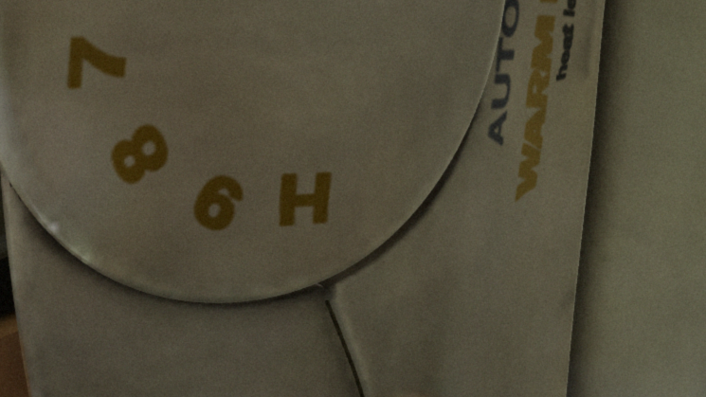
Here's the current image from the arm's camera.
The spot at pixel (x=327, y=336) has a depth from the camera of 8.2cm.
The spot at pixel (x=258, y=300) has a depth from the camera of 7.8cm.
The spot at pixel (x=593, y=104) has a depth from the camera of 9.5cm.
